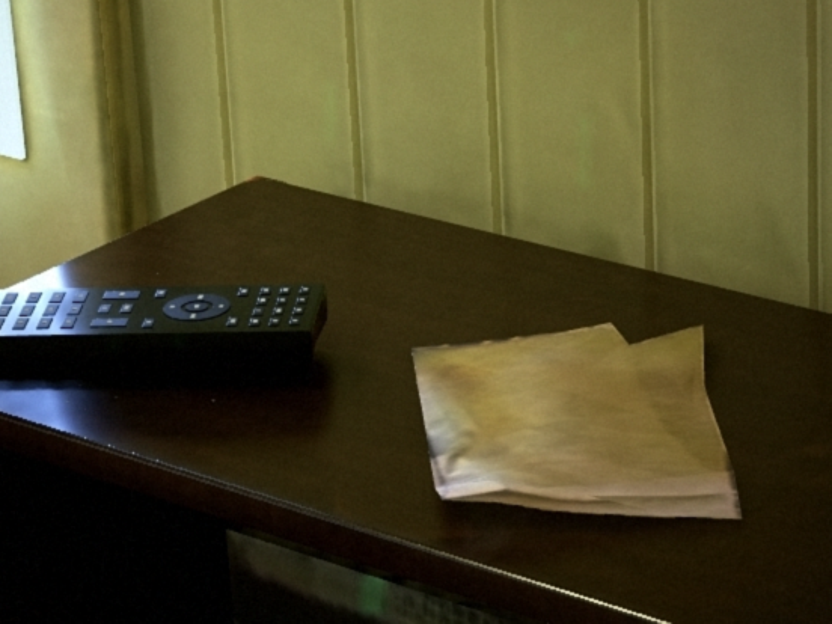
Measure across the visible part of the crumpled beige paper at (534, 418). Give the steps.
Physical size: about 11.2 cm
Edges: (423, 417), (715, 422)
Apparent size = sqrt((715 - 423)^2 + (422 - 417)^2) = 292 px
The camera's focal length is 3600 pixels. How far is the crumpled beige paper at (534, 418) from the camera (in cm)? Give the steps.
Distance from the camera = focal length * physical size / apparent size = 3600 * 11.2 / 292 = 138.1 cm
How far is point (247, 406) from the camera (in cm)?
141.1
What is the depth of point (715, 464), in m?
1.33
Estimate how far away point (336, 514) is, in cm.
131.4
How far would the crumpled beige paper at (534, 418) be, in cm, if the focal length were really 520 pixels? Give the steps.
Distance from the camera = focal length * physical size / apparent size = 520 * 11.2 / 292 = 19.9 cm
